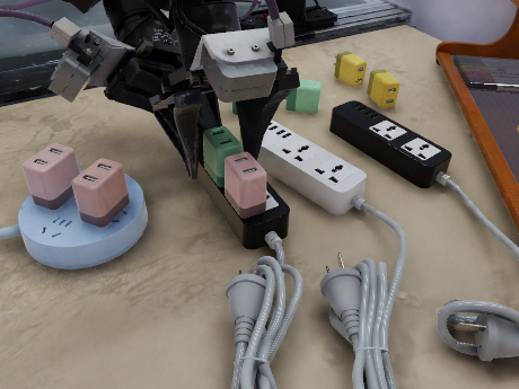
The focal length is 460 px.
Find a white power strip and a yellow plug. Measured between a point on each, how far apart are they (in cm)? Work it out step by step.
White power strip: pixel (323, 183), depth ~ 47.4 cm
Yellow plug: pixel (385, 81), depth ~ 65.1 cm
Gap across the image ~ 16.8 cm
Depth gap = 65.1 - 47.4 = 17.7 cm
Total distance = sqrt(gap across the image**2 + depth gap**2) = sqrt(16.8**2 + 17.7**2) = 24.4 cm
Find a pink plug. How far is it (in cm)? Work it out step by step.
Pixel: (49, 189)
Edges: (45, 149), (62, 205)
Size in the image = sqrt((62 - 45)**2 + (205 - 149)**2) = 59 px
Physical size ~ 5.3 cm
Distance = focal length * physical size / size in the image = 460 * 5.3 / 59 = 41.3 cm
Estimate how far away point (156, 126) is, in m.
0.597
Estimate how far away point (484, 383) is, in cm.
34.2
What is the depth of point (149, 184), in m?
0.504
